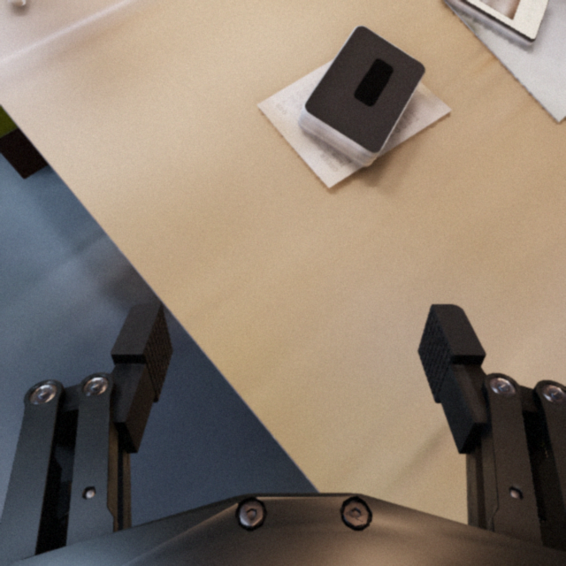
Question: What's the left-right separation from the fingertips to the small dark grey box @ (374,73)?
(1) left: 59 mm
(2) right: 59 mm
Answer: (2)

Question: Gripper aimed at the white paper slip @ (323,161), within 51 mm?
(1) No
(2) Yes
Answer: (2)

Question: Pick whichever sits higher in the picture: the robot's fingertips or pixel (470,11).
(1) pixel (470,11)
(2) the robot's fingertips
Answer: (1)

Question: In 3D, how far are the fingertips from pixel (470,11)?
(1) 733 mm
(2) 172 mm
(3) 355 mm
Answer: (3)

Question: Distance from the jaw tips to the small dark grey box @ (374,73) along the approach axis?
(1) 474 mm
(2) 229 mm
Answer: (2)

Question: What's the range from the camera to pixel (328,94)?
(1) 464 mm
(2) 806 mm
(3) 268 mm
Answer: (3)

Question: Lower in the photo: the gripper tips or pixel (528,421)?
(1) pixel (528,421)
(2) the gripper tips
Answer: (1)

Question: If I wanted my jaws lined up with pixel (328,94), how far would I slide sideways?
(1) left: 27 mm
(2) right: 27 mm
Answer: (2)

